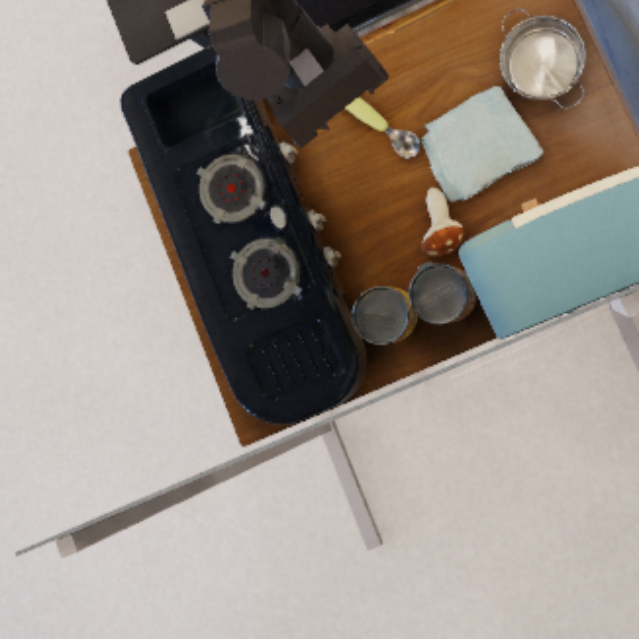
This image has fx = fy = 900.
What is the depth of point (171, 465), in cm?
182.2
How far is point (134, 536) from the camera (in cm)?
182.4
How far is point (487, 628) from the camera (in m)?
1.695
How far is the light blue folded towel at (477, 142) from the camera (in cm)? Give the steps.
Physical size ≈ 12.2 cm
Edges: (431, 169), (521, 118)
Apparent size = √((521 - 431)² + (169 - 118)²) = 103 px
Distance from the camera = focal length × physical size / apparent size = 900 × 12.2 / 103 = 106.6 cm
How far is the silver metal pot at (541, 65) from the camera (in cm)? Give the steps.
Physical size ≈ 9.6 cm
Edges: (529, 97), (555, 18)
Apparent size = √((555 - 529)² + (97 - 18)²) = 83 px
Distance from the camera = focal length × physical size / apparent size = 900 × 9.6 / 83 = 104.1 cm
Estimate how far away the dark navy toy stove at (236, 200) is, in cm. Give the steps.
Physical size ≈ 45.7 cm
Edges: (180, 60), (321, 412)
Apparent size = √((321 - 180)² + (412 - 60)²) = 379 px
Distance from the camera = focal length × physical size / apparent size = 900 × 45.7 / 379 = 108.5 cm
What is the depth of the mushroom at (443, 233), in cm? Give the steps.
Physical size ≈ 6.5 cm
Edges: (442, 254), (446, 201)
Apparent size = √((446 - 442)² + (254 - 201)²) = 53 px
Distance from the camera = focal length × physical size / apparent size = 900 × 6.5 / 53 = 110.4 cm
